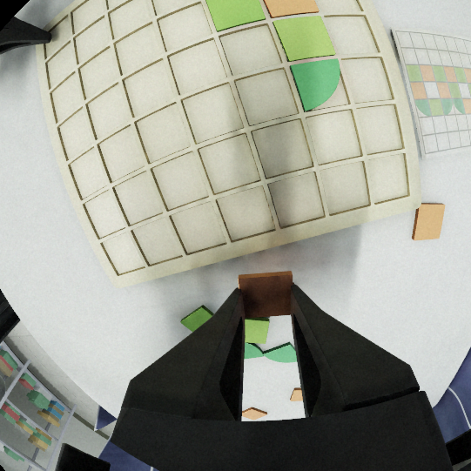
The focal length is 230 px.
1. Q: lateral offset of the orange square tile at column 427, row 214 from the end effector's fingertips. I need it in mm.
111 millimetres right
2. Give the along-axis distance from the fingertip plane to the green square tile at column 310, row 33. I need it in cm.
About 4 centimetres
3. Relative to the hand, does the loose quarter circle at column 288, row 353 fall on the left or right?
Right
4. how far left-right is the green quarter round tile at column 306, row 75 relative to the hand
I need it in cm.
2 centimetres right
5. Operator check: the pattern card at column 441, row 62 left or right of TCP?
Right
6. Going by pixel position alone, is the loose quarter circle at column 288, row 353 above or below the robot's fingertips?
Below
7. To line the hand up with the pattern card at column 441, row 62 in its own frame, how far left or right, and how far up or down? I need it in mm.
119 millimetres right; 144 millimetres up
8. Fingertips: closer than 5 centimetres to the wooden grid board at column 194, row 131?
No
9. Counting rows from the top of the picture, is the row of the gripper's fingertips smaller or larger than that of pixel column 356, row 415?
Smaller
